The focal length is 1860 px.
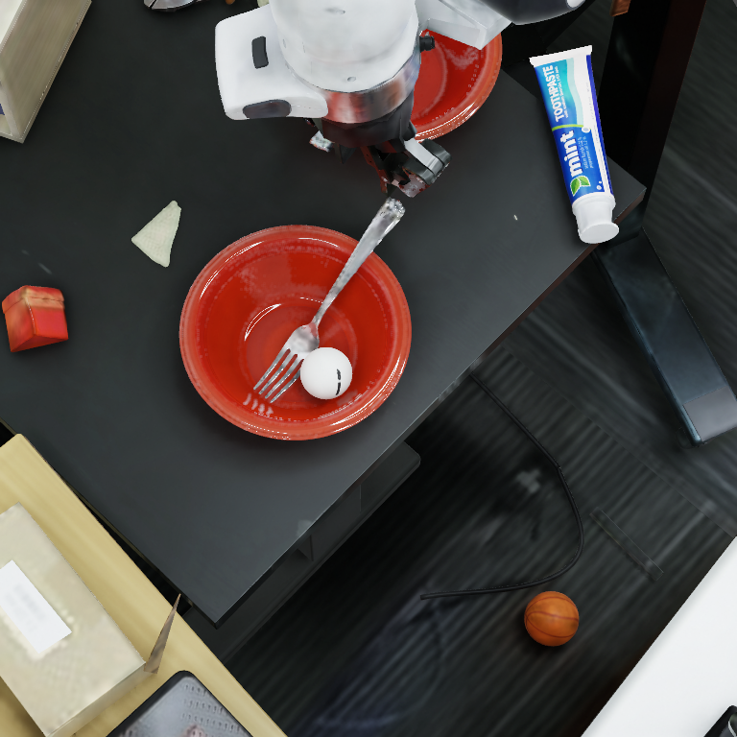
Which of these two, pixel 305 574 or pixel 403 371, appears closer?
pixel 403 371

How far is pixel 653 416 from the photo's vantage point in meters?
2.226

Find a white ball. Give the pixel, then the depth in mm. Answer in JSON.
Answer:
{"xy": [329, 368], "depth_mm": 1410}

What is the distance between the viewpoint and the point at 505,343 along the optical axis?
2.259 meters

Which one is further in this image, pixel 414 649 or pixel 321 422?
pixel 414 649

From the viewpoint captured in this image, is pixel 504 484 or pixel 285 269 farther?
pixel 504 484

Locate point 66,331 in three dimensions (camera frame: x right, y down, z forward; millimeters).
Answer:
(-237, -29, 1461)

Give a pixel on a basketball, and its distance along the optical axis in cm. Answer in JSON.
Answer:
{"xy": [557, 629], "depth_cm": 207.0}

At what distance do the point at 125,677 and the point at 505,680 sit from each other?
882 millimetres

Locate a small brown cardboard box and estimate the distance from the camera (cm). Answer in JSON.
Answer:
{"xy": [66, 670], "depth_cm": 129.9}

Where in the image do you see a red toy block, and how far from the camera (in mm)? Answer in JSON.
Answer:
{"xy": [36, 319], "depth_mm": 1430}

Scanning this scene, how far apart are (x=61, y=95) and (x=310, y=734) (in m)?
0.858

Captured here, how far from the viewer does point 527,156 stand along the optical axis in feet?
4.991

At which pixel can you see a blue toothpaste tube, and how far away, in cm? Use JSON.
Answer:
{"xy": [566, 69], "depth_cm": 152.8}

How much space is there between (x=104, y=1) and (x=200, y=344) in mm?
346

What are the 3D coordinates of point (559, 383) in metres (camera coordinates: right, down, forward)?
(0.231, 0.018, 2.240)

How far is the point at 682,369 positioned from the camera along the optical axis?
216.4 centimetres

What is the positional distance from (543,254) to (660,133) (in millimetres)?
529

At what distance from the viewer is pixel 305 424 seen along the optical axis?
4.542 ft

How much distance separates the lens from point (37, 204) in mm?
1503

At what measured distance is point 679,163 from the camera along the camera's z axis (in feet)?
7.711

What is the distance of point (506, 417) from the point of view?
7.295 feet

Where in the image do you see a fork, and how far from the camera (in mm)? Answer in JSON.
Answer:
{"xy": [305, 344], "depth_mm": 1447}
